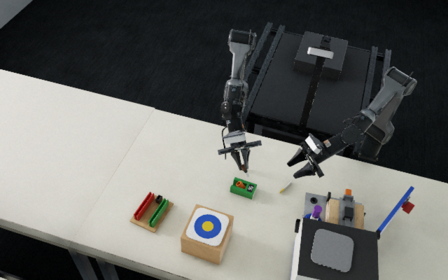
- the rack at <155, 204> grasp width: 0.1 metres.
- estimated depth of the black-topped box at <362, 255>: 1.3 metres.
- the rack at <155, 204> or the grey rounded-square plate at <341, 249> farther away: The rack.
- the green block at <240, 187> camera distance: 1.6 metres.
